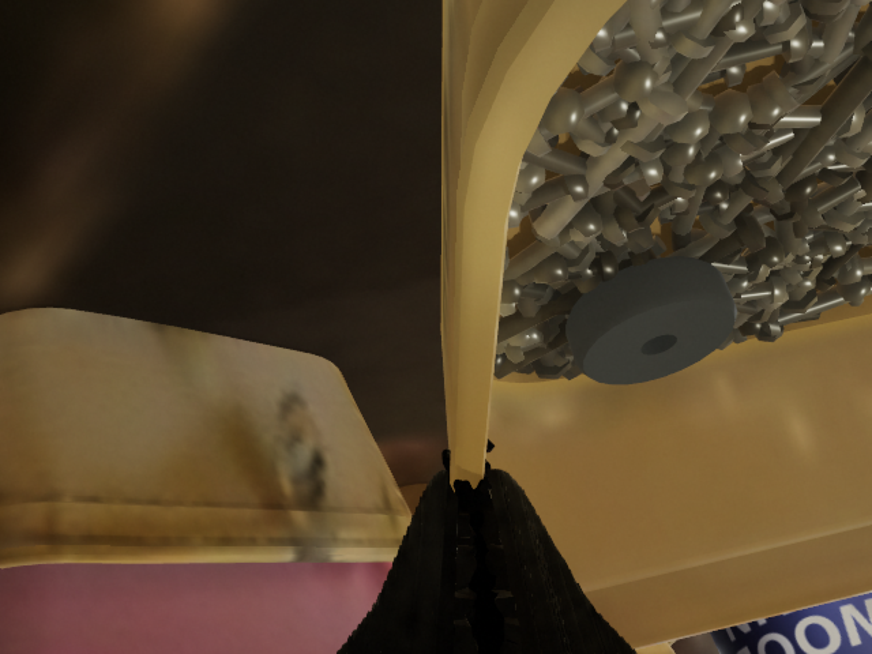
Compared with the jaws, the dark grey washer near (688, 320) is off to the right.
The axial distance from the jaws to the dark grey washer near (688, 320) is 2.4 inches.
